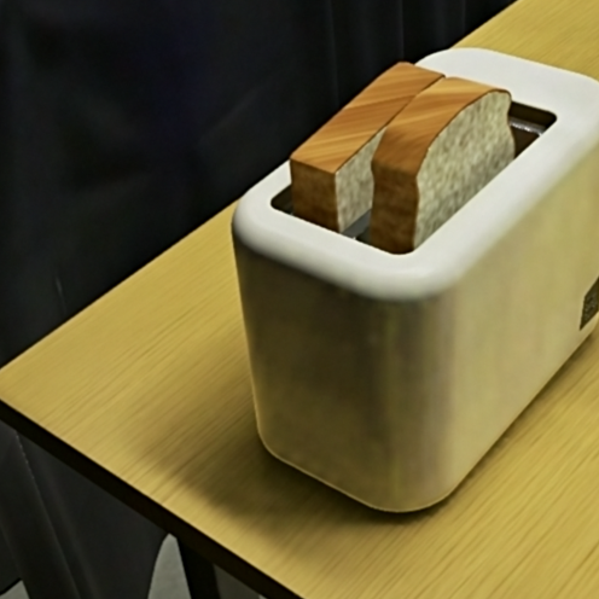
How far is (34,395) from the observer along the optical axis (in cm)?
73.2

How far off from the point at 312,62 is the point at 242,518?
0.86 m

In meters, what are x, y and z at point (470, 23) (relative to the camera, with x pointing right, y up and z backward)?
(0.238, 0.384, -1.651)

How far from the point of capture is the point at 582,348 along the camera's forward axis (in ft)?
2.37

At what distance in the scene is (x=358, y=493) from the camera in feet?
2.05

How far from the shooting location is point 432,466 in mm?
604

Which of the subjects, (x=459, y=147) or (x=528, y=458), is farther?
(x=528, y=458)

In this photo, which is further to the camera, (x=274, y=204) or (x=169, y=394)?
(x=169, y=394)

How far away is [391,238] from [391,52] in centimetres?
96.7

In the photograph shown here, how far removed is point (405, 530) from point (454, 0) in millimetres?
1062

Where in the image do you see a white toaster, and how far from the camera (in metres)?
(428, 379), 0.565 metres

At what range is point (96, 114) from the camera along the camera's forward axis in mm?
1174

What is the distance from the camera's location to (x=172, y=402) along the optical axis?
0.72m

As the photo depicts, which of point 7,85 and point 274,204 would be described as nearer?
point 274,204

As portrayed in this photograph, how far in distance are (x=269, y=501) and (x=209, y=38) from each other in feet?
2.37

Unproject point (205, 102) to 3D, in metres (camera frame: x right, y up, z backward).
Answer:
(-0.102, 0.213, -1.274)

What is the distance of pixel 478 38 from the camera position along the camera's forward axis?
1049mm

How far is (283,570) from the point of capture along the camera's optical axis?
609 millimetres
